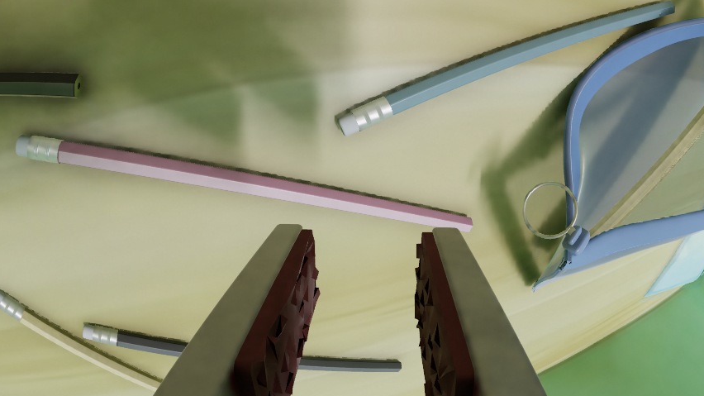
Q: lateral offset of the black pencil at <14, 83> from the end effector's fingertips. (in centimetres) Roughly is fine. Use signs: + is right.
-11

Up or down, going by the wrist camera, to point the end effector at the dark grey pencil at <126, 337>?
down

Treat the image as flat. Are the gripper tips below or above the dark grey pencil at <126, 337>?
above

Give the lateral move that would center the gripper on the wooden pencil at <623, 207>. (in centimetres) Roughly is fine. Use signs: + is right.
13

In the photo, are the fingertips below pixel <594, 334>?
no

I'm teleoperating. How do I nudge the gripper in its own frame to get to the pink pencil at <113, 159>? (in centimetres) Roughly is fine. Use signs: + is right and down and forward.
[-8, -2, 3]

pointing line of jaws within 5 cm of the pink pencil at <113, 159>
no

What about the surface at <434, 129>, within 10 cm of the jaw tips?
yes

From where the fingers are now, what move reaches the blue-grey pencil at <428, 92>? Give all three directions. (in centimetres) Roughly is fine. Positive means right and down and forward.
[2, -3, 6]

